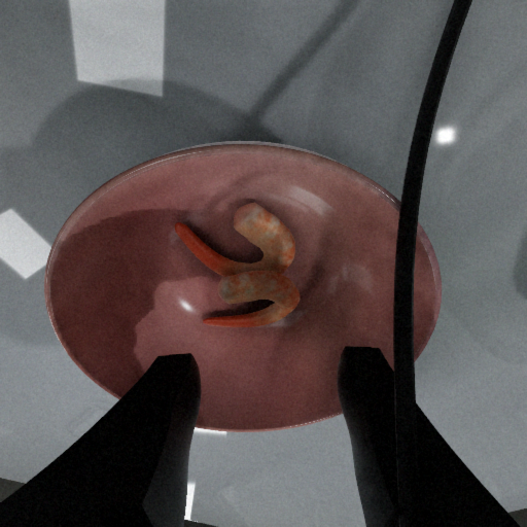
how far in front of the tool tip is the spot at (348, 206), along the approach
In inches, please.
1.3 in
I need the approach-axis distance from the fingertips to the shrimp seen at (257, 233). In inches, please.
1.4 in
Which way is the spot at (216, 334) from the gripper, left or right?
left
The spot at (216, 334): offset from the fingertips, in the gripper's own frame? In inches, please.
1.1 in left, 1.1 in down and 1.7 in forward
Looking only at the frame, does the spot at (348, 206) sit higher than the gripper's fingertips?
yes
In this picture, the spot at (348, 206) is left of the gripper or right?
right
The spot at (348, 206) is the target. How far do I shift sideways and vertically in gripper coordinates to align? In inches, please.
1.2 in right and 2.0 in up
